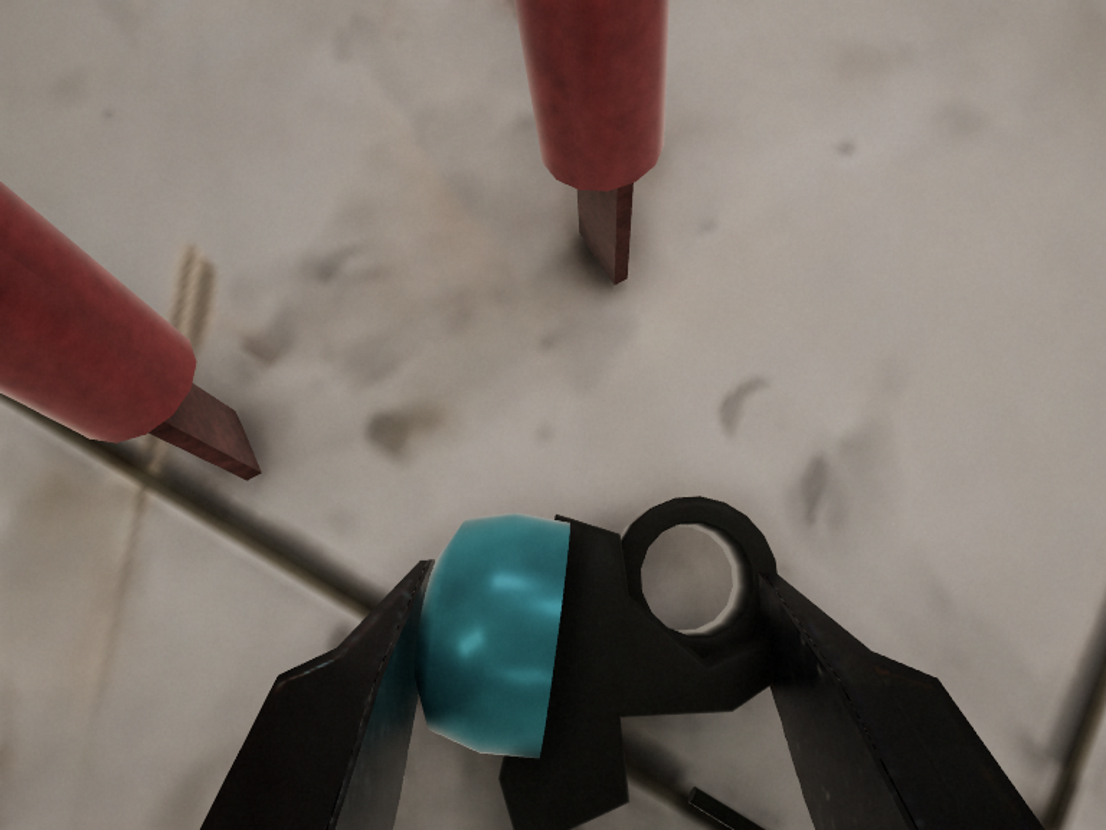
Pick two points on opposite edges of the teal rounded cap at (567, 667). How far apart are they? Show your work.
Physical size ≈ 5.0 cm
Opposite edges: (416, 682), (771, 649)
Apparent size = √((771 − 416)² + (682 − 649)²) = 357 px
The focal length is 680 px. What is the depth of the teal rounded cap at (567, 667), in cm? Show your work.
Distance from the camera = focal length × physical size / apparent size = 680 × 5.0 / 357 = 9.5 cm
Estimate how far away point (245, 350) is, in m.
0.14
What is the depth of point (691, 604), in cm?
13.3
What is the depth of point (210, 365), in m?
0.14
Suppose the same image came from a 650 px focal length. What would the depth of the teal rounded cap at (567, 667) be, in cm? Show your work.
Distance from the camera = focal length × physical size / apparent size = 650 × 5.0 / 357 = 9.1 cm
